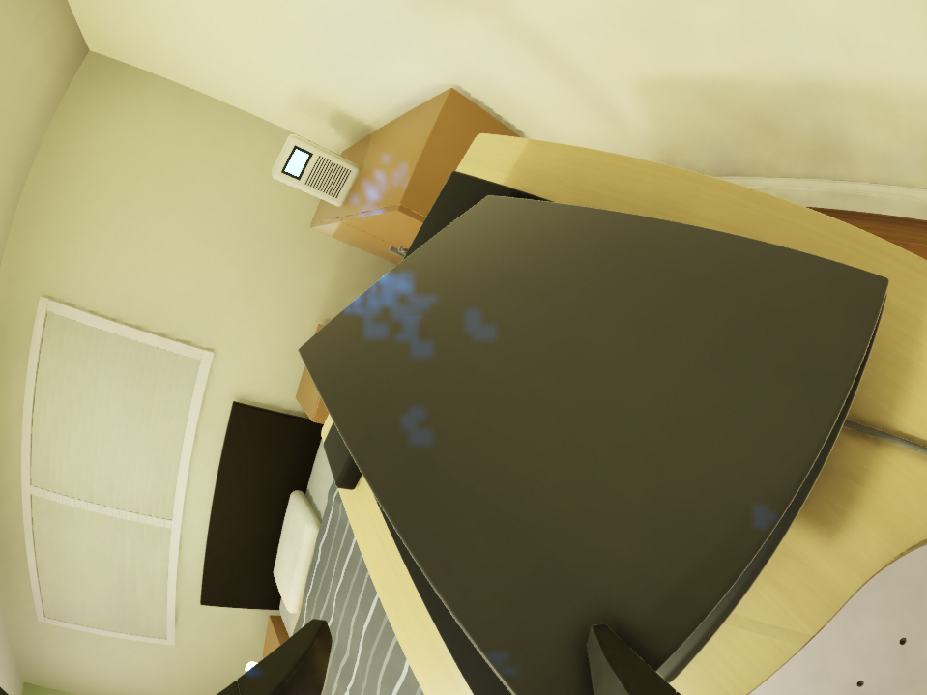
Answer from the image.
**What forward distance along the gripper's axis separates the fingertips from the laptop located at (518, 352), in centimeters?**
Estimated 12.8 cm.

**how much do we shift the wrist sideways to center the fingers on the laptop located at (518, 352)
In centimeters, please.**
I'd say 2.6 cm right.

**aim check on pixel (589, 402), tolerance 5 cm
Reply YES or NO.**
NO

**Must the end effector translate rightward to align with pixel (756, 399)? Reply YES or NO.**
YES

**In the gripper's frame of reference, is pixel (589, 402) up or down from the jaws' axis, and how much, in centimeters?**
The gripper should go 4.6 cm up.

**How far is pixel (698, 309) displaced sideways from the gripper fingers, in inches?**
Roughly 4.2 in right for pixel (698, 309).

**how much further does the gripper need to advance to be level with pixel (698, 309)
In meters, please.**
Around 0.095 m to go.

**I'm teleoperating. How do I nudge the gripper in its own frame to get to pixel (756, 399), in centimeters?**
Shift 10.9 cm right, 5.7 cm up and 4.5 cm forward.

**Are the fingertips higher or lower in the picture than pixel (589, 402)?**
The fingertips are lower in the picture.

